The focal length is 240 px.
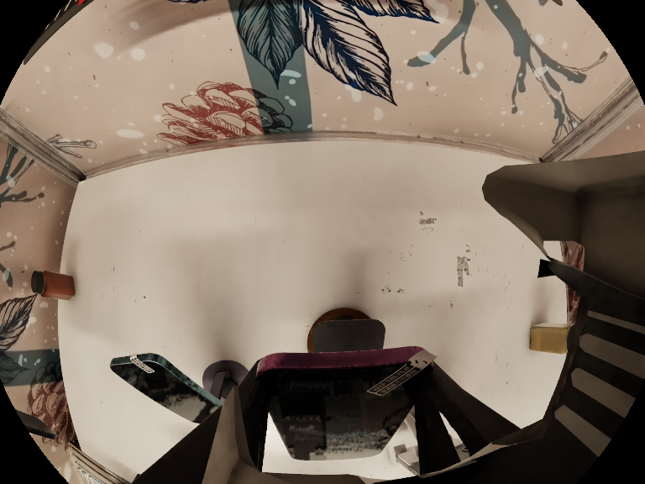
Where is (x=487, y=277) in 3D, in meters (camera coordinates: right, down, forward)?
(0.257, 0.056, 0.312)

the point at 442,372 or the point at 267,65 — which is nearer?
the point at 442,372

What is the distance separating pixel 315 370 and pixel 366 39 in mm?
347

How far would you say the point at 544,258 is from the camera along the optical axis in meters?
0.317

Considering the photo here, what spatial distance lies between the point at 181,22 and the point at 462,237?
0.494 meters

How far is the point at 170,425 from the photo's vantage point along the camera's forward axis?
0.256 m

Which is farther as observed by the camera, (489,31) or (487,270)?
(487,270)

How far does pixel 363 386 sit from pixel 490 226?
372 mm

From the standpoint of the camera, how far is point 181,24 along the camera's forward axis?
0.575 feet

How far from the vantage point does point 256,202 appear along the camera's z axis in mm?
343

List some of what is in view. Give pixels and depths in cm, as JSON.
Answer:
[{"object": "reddish-brown spice jar", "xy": [51, 281], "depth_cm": 24.5}, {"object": "phone", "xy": [371, 406], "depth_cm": 9.1}]

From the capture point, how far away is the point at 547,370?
265 mm

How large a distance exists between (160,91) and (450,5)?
42.6 cm

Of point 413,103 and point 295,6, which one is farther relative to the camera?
point 413,103

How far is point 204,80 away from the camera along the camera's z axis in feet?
0.897

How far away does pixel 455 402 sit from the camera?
0.062 m

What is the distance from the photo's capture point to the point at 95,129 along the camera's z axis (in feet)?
0.969

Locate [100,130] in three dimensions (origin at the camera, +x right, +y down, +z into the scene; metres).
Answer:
(-0.450, -0.226, 0.303)
